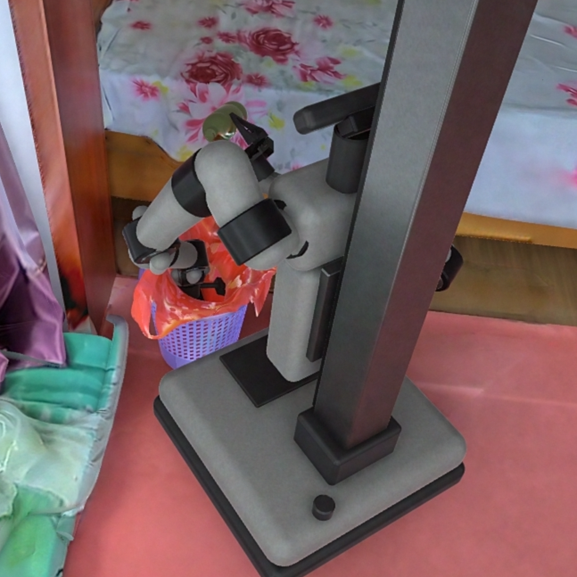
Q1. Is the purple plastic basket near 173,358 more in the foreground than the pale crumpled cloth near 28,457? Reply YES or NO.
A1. NO.

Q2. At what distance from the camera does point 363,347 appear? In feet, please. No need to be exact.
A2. Around 4 feet.

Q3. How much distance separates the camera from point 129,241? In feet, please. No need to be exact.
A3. Around 4 feet.

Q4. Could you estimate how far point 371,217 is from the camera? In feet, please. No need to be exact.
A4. Around 3 feet.

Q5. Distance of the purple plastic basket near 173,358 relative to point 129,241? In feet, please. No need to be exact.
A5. Around 2 feet.

